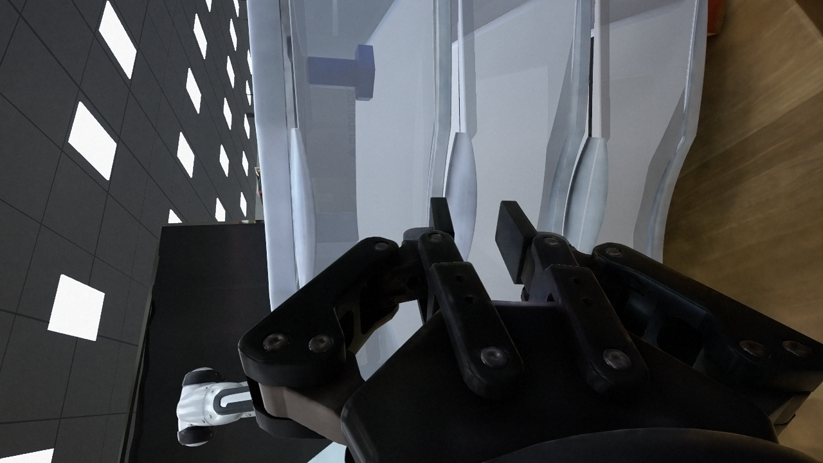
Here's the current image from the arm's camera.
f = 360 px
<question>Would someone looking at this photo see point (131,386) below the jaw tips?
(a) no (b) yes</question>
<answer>(b) yes</answer>
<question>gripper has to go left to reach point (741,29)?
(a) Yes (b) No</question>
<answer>(b) No</answer>
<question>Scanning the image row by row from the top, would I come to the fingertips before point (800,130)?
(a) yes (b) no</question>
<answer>(b) no</answer>
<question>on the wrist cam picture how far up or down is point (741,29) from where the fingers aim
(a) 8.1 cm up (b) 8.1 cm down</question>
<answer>(a) 8.1 cm up</answer>
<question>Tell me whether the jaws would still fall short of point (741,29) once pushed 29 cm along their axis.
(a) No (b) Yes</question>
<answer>(a) No</answer>
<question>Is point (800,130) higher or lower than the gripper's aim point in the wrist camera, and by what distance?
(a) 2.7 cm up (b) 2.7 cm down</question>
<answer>(a) 2.7 cm up</answer>
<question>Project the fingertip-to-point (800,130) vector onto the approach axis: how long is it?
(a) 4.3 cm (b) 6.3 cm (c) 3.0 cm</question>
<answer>(b) 6.3 cm</answer>
